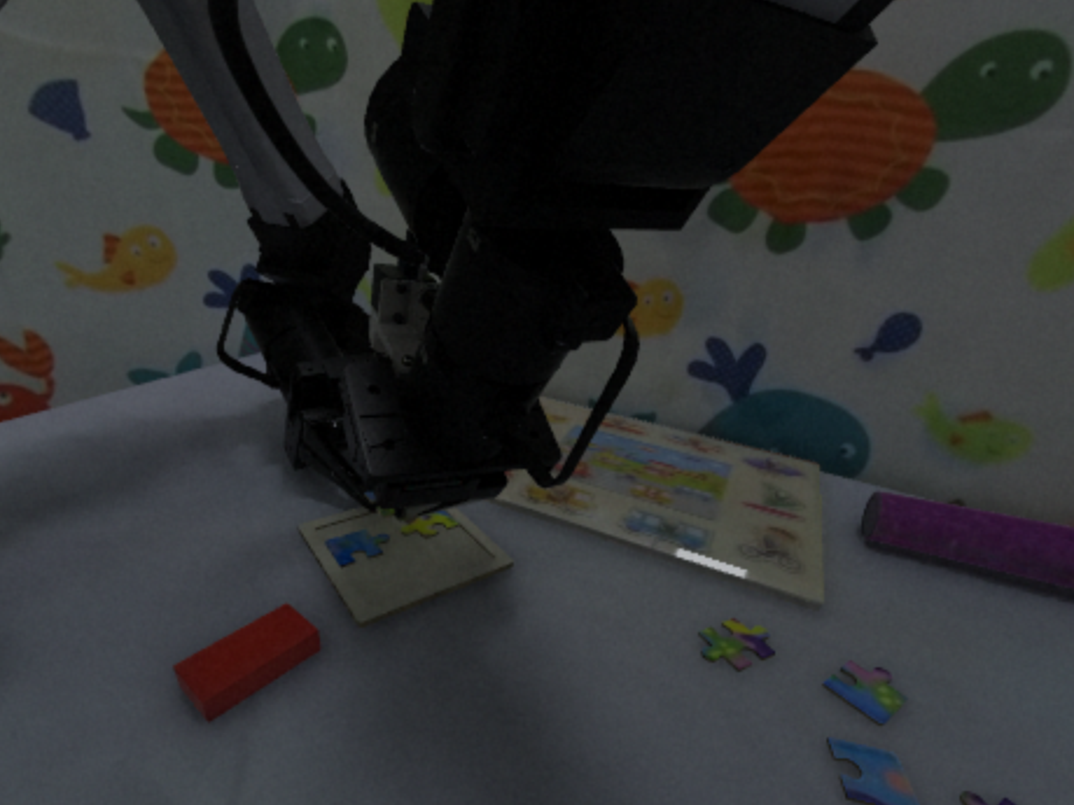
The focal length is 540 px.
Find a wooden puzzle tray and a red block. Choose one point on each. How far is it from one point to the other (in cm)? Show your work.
Wooden puzzle tray: at (379, 586), depth ≈ 33.0 cm
Red block: at (255, 649), depth ≈ 26.6 cm
Offset in the image plane ≈ 5.1 cm
Depth offset = 33.0 - 26.6 = 6.4 cm
Total distance = sqrt(offset in the image plane^2 + depth offset^2) = sqrt(5.1^2 + 6.4^2) = 8.2 cm
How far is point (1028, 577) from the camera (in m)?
0.372
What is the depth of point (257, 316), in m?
0.429
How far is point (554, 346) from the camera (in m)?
0.183
